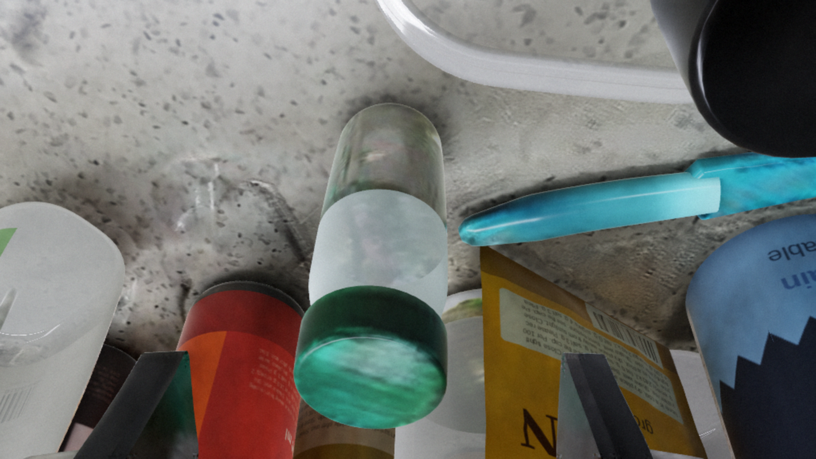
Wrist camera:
distance camera the blue rod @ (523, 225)
[a] 143mm
[b] 455mm
[c] 310mm
[d] 211mm
Answer: [c]
How much farther forward along the gripper's pointing direction is pixel (72, 158) than the fingertips?
[a] 374mm
[b] 789mm
[c] 1661mm
[d] 178mm
Answer: [d]
Estimate the distance from the fingertips to pixel (355, 433).
[a] 110mm
[b] 231mm
[c] 159mm
[d] 335mm
Answer: [b]
How far ahead of your fingertips is pixel (486, 317), counting only the way the gripper faces?
[a] 60mm
[b] 150mm
[c] 95mm
Answer: [b]
Measure the sideways offset of the blue rod from the jaws.
[a] 50mm to the left
[b] 50mm to the right
Answer: [b]
Does reaching pixel (72, 158) mean moving the hand left or right?
[a] left
[b] right
Answer: [a]
